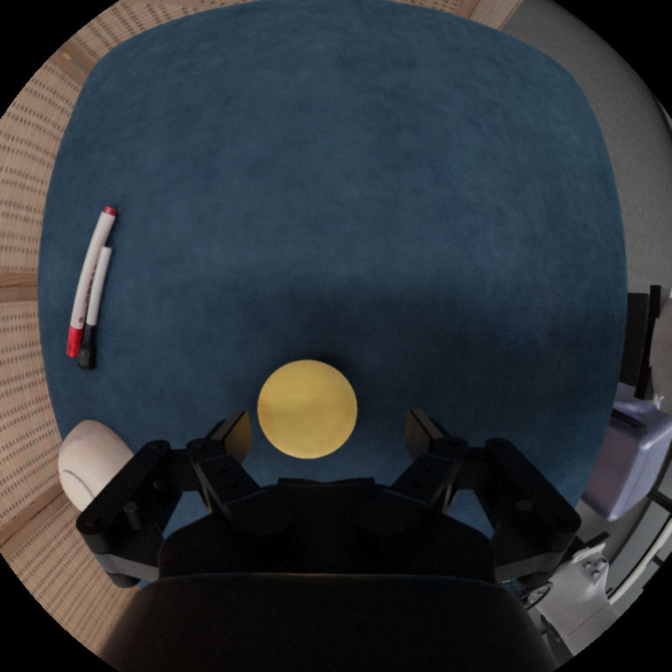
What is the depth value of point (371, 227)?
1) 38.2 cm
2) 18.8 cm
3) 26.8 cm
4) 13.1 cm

2

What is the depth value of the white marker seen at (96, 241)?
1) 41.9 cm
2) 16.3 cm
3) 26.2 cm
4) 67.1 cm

2

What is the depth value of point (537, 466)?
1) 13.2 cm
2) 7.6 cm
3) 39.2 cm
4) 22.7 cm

4

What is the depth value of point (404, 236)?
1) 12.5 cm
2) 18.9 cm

2

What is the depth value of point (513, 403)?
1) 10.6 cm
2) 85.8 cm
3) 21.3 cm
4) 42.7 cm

3

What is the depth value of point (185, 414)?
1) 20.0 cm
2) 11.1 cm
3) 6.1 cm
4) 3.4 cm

1

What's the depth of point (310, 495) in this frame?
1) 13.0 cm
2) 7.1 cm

2

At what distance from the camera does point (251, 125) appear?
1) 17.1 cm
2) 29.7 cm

1

